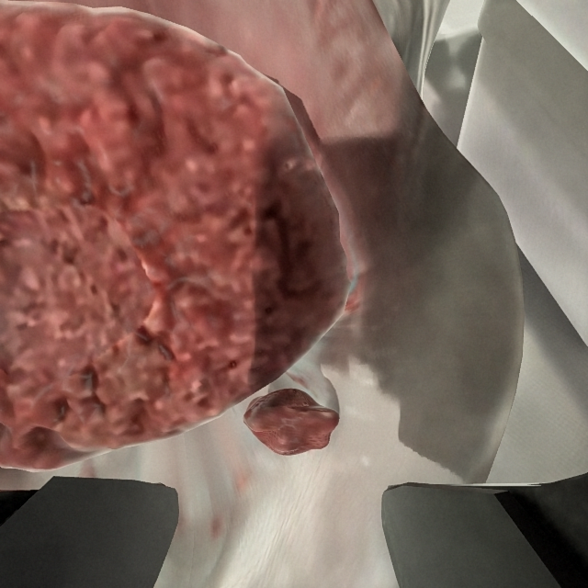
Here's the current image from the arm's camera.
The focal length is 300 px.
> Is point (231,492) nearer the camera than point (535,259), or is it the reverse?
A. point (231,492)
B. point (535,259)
A
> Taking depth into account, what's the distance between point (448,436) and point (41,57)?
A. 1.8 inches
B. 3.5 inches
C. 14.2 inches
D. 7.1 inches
D
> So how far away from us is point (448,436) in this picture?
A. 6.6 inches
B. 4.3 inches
B
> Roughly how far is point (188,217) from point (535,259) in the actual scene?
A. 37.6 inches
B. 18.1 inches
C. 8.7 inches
C
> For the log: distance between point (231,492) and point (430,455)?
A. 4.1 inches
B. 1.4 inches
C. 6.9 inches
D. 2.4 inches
A
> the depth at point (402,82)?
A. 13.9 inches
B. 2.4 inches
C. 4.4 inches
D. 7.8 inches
C
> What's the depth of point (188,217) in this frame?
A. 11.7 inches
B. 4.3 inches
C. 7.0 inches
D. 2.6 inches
B
